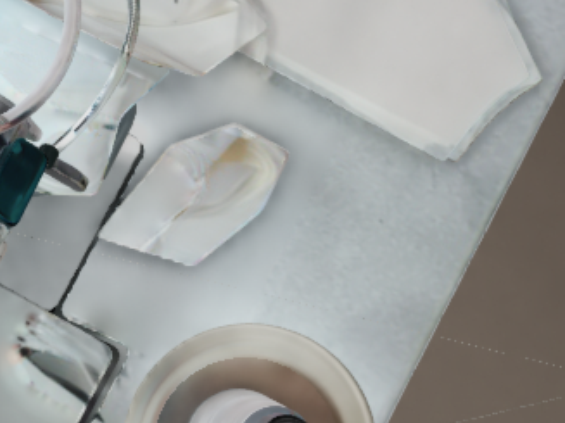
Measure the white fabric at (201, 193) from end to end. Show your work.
Real span ≈ 9.3 cm
Endpoints: (152, 253), (253, 132)
Apparent span = √((253 − 152)² + (253 − 132)²) = 158 px
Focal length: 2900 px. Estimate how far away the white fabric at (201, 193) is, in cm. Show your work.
Distance from the camera = focal length × real span / apparent span = 2900 × 9.3 / 158 = 170.7 cm
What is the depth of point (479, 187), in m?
1.69
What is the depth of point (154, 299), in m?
1.65
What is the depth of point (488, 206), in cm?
169.1
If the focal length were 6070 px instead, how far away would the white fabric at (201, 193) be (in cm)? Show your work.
Distance from the camera = focal length × real span / apparent span = 6070 × 9.3 / 158 = 357.3 cm
